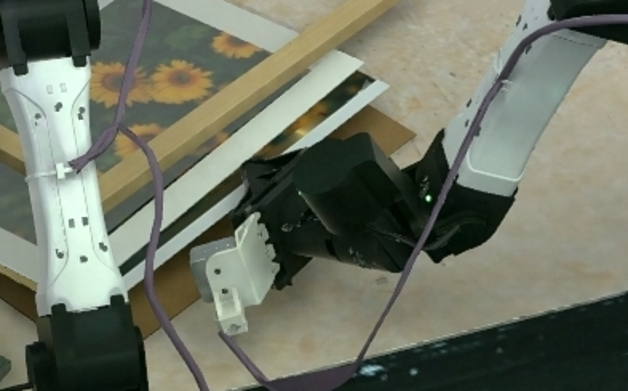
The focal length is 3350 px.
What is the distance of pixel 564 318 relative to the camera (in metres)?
2.823

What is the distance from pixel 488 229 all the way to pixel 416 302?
16.7 cm

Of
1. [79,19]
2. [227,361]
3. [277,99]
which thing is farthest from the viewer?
[277,99]

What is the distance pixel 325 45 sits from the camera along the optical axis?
2989 millimetres

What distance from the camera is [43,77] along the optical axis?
2.566 m

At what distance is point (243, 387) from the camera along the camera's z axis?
107.94 inches

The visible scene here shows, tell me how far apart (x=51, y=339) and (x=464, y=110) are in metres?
0.384

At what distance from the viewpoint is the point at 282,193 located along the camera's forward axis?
9.028ft

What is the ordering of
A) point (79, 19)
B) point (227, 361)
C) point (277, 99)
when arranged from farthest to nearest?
point (277, 99) > point (227, 361) > point (79, 19)

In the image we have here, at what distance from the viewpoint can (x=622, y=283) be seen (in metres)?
2.864

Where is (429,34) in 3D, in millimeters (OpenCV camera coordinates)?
(106, -148, 3084)

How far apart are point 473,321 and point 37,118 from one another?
0.459m

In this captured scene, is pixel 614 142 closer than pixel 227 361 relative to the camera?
No

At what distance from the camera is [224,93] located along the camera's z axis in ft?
9.600

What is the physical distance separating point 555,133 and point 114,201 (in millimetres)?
424

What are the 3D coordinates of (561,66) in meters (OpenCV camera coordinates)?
(0.192, -0.100, 2.597)

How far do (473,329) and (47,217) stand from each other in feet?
1.411

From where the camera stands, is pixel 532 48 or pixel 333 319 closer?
pixel 532 48

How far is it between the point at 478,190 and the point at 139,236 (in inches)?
12.45

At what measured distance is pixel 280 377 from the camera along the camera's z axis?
2.752 meters

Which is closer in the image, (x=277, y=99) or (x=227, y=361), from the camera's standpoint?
(x=227, y=361)

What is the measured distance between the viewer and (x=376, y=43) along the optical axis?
10.068ft

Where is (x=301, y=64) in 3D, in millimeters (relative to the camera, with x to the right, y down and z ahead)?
(-11, -116, 2971)
